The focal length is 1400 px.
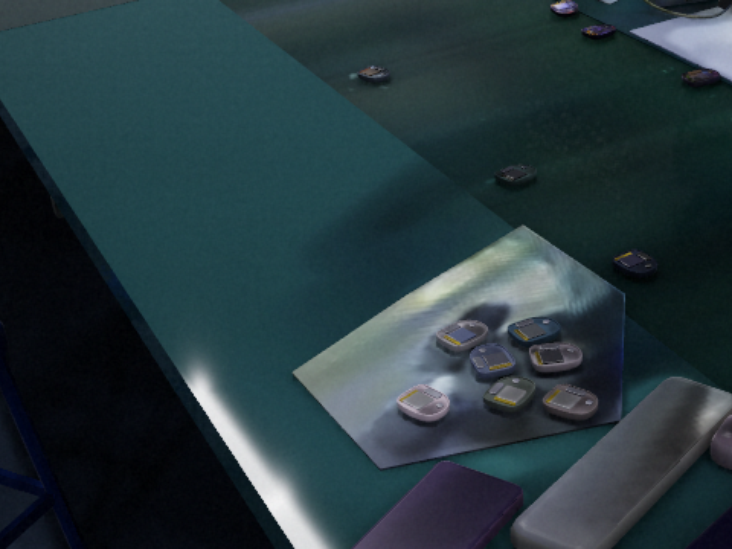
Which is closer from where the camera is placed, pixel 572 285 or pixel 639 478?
pixel 639 478

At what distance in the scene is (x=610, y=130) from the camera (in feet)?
5.233

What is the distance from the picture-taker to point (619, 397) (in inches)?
43.98

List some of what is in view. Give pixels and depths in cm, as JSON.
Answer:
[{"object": "pale pink electronic module", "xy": [436, 406], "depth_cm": 111.4}]

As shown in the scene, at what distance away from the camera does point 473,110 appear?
1680mm

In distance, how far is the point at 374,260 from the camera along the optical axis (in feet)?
4.449

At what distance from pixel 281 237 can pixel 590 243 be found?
30.9 centimetres

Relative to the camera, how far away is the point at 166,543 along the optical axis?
2161 mm

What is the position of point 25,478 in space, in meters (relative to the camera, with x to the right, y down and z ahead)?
(-0.504, 0.301, 2.072)

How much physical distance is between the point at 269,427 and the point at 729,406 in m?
0.362

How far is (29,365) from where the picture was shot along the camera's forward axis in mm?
2652

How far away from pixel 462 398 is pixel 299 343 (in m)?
0.174

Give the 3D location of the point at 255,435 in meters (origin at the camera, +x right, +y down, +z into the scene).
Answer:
(-0.089, 0.129, 1.122)

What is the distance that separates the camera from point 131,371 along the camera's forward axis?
2.600 metres

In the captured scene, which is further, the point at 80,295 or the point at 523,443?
the point at 80,295

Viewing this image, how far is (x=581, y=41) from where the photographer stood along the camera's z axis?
6.055ft

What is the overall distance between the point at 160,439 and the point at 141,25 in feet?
2.442

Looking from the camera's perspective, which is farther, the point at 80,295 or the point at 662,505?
the point at 80,295
